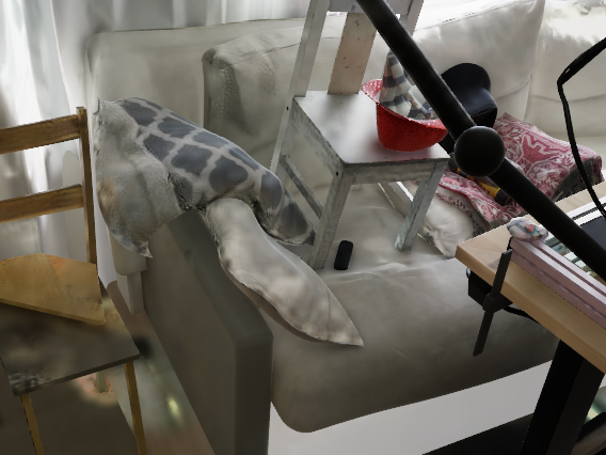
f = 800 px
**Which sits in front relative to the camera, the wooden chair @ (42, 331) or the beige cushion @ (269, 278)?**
The beige cushion

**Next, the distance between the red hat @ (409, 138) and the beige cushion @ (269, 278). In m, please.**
Approx. 0.46 m

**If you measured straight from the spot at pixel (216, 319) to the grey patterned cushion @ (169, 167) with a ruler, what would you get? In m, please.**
Approx. 0.31 m

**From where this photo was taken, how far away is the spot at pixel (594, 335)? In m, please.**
Approx. 1.16 m

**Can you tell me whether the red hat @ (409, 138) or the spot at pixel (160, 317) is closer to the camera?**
The red hat @ (409, 138)

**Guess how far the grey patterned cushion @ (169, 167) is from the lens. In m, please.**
Approx. 1.58 m

